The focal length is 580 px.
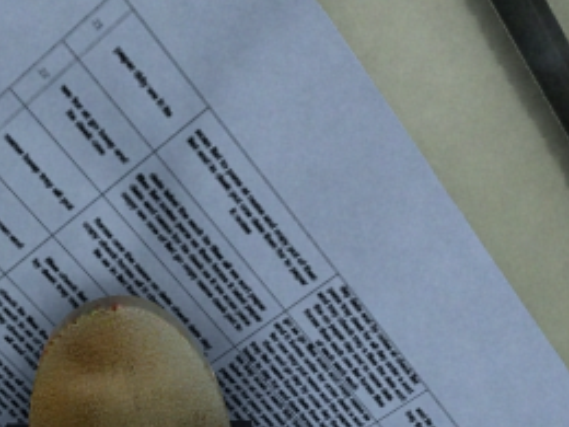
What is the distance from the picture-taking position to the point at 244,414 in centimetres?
15.8

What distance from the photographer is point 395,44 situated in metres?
0.142

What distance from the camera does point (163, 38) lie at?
0.126 metres

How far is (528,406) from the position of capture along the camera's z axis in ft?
0.586

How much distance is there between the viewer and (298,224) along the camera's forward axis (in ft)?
0.481

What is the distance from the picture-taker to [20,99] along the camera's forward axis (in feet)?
0.395

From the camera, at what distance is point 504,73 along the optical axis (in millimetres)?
151

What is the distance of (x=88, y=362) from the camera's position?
125 mm
